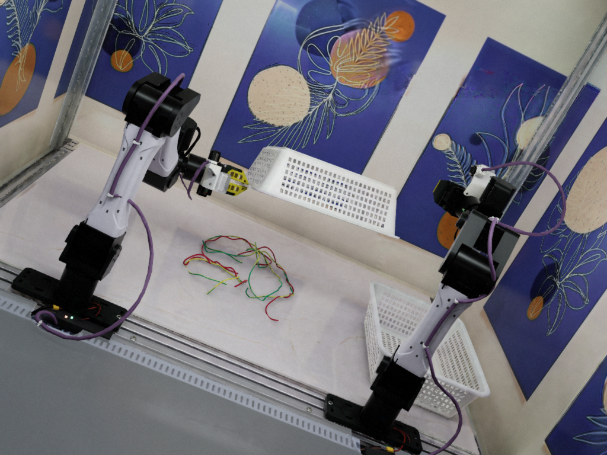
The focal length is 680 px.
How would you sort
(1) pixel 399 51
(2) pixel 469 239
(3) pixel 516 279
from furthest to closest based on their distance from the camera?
(1) pixel 399 51
(3) pixel 516 279
(2) pixel 469 239

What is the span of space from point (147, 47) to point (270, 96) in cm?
35.5

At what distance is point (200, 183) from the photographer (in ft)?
4.724

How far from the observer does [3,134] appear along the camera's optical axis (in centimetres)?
149.1

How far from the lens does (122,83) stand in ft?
6.127

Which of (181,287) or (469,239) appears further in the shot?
(181,287)

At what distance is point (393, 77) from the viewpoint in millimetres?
1844

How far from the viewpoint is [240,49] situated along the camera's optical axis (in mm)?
1827

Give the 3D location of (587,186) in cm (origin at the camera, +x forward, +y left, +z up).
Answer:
(156.5, -65.4, 9.4)

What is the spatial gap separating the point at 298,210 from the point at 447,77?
559mm

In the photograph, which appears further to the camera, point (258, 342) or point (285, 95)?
point (285, 95)

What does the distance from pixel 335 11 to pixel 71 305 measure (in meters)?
1.047

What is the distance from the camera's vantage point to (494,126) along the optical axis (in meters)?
1.887

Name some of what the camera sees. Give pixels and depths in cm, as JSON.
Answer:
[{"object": "white basket", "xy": [276, 169], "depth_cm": 140.8}]

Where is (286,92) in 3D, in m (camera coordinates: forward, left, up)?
(1.866, 0.048, 0.372)

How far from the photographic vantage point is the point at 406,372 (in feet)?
4.080

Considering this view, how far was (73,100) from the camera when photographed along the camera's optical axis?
6.110ft

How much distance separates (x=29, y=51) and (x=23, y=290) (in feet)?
1.792
